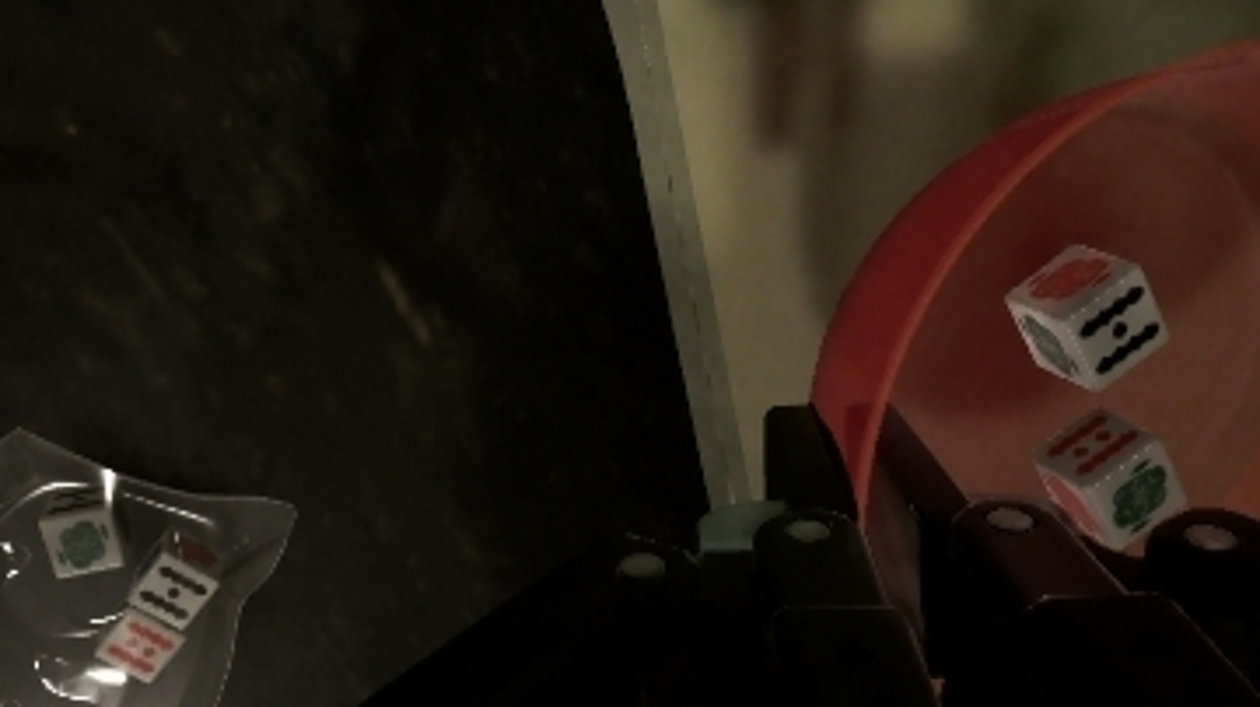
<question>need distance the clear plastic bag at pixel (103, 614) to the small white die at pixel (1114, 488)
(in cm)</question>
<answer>It's about 21.6 centimeters.</answer>
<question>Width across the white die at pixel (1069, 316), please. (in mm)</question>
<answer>Around 23 millimeters, I'd say.</answer>
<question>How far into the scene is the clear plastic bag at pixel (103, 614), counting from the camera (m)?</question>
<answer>It's roughly 0.267 meters from the lens.</answer>
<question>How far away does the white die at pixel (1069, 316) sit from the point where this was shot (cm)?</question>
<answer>That's 18.2 centimeters.</answer>
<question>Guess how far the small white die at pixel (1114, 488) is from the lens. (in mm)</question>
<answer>Roughly 194 millimeters from the viewpoint.</answer>
